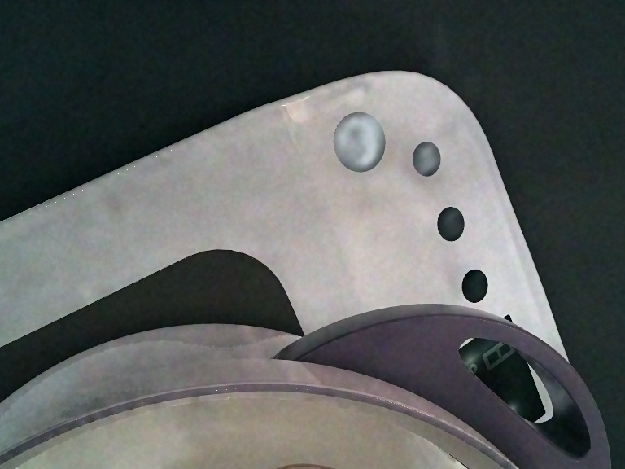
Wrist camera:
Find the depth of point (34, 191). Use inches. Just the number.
7.2
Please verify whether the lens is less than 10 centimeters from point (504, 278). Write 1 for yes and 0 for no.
0
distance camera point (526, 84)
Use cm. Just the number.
20.3
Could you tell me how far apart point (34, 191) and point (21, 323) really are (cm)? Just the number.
3.8
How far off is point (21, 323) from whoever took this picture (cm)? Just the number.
15.5
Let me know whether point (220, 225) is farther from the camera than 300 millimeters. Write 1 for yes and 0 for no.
0
